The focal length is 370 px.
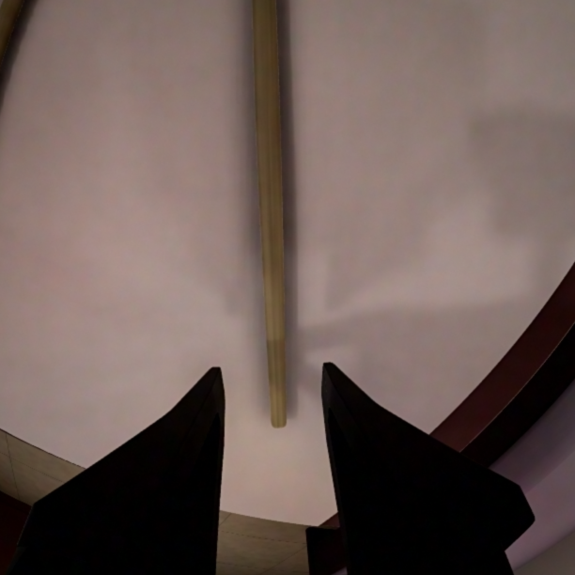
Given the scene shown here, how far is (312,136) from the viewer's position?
4.07 inches

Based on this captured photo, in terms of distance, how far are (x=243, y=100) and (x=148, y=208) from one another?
0.05 metres

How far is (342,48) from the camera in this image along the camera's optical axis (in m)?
0.09

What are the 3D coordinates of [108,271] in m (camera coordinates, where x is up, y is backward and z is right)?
(0.005, -0.121, -0.064)

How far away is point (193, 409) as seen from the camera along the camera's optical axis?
0.264 ft

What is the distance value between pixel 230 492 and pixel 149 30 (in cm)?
22.6

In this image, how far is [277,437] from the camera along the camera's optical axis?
168mm

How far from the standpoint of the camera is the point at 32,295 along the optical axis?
12.4 cm

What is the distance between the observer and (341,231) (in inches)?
4.68

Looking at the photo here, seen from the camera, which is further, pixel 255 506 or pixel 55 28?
pixel 255 506

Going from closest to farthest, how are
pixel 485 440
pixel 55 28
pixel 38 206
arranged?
pixel 55 28 < pixel 38 206 < pixel 485 440

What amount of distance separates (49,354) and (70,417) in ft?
0.14

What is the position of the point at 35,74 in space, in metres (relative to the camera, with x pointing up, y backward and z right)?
(0.068, -0.085, -0.082)

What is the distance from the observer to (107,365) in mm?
142

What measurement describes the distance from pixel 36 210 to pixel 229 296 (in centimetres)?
7.8

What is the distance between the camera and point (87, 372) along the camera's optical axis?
5.66 inches

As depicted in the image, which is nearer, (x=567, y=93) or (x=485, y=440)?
(x=567, y=93)
